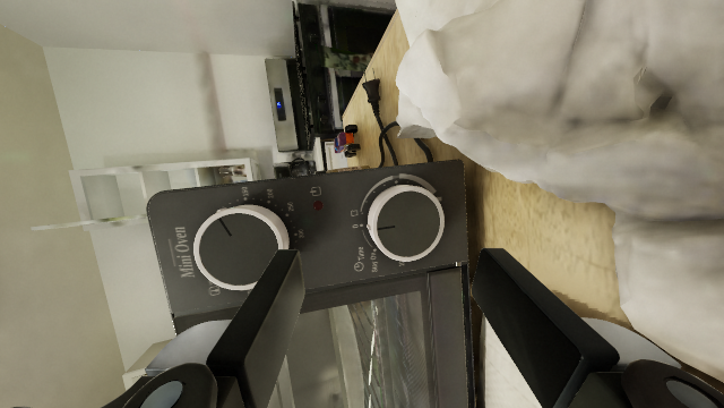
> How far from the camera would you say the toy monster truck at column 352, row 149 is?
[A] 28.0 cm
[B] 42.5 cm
[B] 42.5 cm
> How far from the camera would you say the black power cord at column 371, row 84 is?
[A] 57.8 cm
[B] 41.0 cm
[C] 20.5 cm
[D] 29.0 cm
[D] 29.0 cm
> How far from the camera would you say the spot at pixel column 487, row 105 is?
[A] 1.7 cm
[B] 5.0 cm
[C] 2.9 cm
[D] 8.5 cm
[D] 8.5 cm
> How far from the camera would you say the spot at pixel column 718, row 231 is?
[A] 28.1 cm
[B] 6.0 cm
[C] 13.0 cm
[B] 6.0 cm
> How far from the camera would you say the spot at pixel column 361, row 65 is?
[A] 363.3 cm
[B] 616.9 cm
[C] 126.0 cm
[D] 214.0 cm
[C] 126.0 cm
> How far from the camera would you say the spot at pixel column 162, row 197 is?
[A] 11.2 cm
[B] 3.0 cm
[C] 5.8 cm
[A] 11.2 cm
